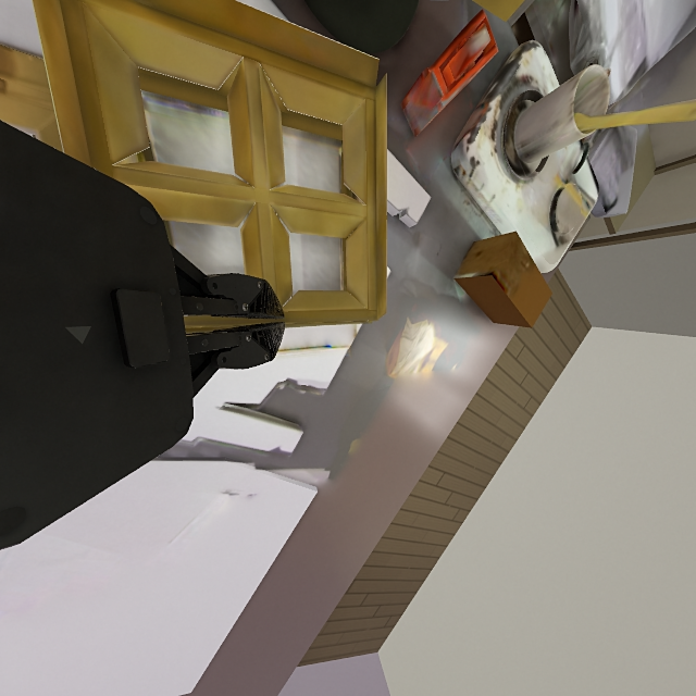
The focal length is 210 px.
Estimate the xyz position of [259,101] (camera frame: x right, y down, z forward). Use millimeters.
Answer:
(-79, -219, 183)

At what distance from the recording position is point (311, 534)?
0.455 m

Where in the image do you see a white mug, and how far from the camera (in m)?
[557,111], 0.296 m

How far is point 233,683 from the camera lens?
1.588 feet

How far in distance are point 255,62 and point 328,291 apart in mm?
201

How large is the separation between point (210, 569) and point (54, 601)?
7.77 inches

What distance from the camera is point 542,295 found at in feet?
1.316

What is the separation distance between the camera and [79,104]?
0.489 ft

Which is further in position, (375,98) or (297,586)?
(297,586)

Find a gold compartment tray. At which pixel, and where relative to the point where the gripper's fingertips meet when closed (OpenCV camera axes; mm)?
(154, 42), offset (-84, -209, -41)

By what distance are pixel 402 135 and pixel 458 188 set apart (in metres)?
0.134

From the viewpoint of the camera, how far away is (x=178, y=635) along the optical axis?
1.281 feet

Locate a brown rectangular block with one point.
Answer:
[508, 265]

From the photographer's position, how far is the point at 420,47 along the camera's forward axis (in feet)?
0.988

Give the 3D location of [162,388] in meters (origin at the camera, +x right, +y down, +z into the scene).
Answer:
(-0.059, 0.013, 0.065)

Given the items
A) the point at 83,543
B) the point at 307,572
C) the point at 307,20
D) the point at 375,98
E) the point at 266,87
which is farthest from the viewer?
the point at 307,572

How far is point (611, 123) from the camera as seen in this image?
11.54 inches

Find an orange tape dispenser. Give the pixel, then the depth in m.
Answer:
(452,63), 0.276 m

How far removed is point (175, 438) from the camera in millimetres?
70

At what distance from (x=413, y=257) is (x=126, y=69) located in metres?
0.367

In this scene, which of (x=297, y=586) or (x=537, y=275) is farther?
(x=297, y=586)
